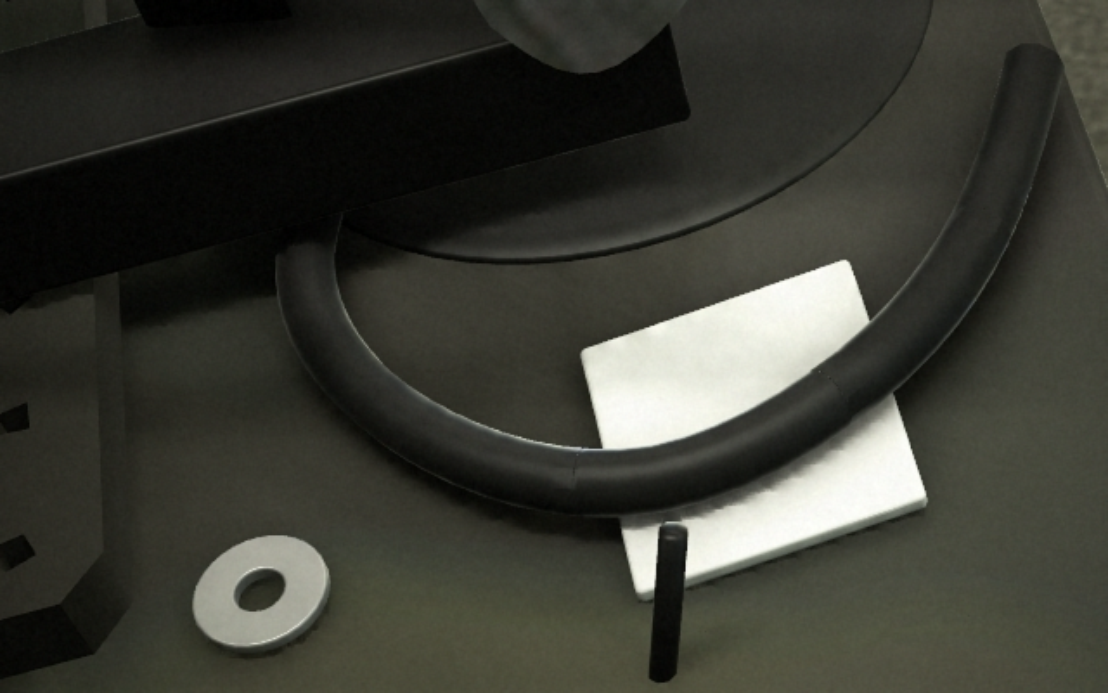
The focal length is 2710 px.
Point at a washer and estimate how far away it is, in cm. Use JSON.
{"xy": [220, 605], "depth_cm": 36.4}
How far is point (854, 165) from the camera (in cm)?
39.8
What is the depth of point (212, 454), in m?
0.388
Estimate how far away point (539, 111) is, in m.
0.387
